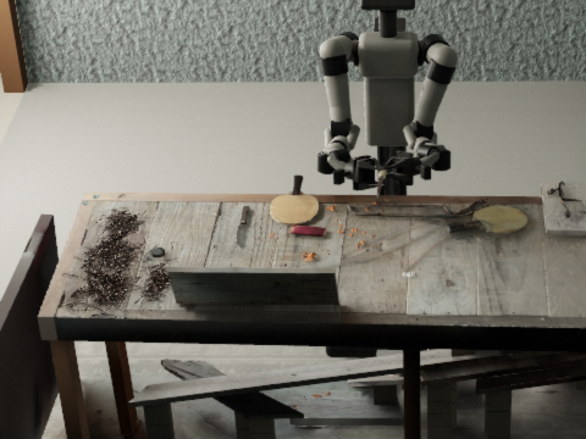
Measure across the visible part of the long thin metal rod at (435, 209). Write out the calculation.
True size ≈ 42.6 cm
Edges: (351, 213), (488, 207)
Size in pixels = √((488 − 351)² + (213 − 207)²) = 137 px
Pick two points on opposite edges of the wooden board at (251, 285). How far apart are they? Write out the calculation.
True size ≈ 47.2 cm
Edges: (170, 285), (338, 285)
Size in pixels = 338 − 170 = 168 px
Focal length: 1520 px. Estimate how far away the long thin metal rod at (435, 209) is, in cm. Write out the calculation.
Distance = focal length × true size ÷ size in pixels = 1520 × 42.6 ÷ 137 = 472.6 cm
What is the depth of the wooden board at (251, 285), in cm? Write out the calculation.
Distance = focal length × true size ÷ size in pixels = 1520 × 47.2 ÷ 168 = 427.0 cm
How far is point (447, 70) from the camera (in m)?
4.956
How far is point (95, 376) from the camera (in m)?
5.583
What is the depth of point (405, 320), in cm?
430.4
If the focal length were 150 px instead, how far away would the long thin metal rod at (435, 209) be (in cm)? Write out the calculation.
Distance = focal length × true size ÷ size in pixels = 150 × 42.6 ÷ 137 = 46.6 cm
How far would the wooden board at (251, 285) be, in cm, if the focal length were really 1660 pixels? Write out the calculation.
Distance = focal length × true size ÷ size in pixels = 1660 × 47.2 ÷ 168 = 466.4 cm
